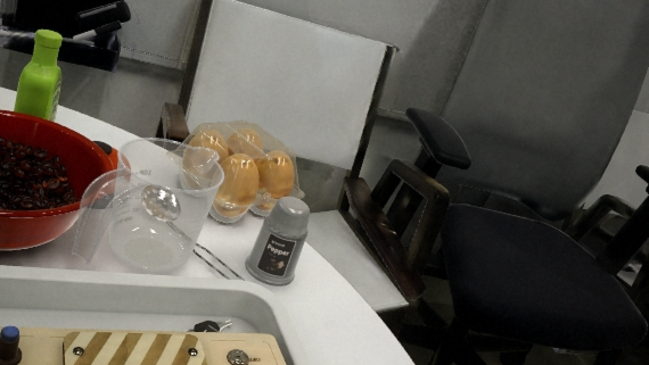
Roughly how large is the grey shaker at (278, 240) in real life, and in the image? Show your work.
Physical span ≈ 7.7 cm
Edges: (265, 282), (293, 197)
Span in pixels = √((293 - 265)² + (282 - 197)²) = 89 px
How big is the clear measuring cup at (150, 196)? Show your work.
Physical span ≈ 10.7 cm
Edges: (138, 268), (161, 138)
Span in pixels = √((161 - 138)² + (268 - 138)²) = 132 px
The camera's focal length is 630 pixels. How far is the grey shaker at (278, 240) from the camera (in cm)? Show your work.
Depth = focal length · physical span / span in pixels = 630 · 7.7 / 89 = 54.5 cm
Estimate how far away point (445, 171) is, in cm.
153.9
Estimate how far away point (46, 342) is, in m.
0.356
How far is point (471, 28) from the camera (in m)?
1.568
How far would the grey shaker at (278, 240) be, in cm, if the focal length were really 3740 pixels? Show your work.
Depth = focal length · physical span / span in pixels = 3740 · 7.7 / 89 = 323.6 cm
